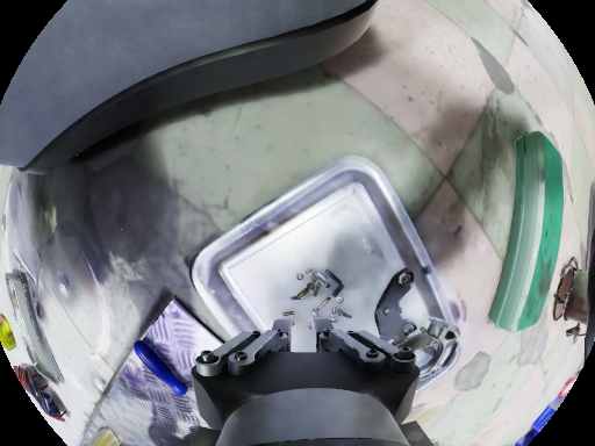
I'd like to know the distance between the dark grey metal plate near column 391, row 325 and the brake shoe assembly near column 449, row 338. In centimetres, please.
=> 7 centimetres
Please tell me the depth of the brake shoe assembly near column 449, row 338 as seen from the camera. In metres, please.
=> 0.18 metres
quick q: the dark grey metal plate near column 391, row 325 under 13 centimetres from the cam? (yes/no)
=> No
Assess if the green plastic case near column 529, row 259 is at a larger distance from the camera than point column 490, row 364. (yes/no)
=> No
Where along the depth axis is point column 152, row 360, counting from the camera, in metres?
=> 0.20 metres
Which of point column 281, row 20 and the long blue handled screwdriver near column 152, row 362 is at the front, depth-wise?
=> Point column 281, row 20
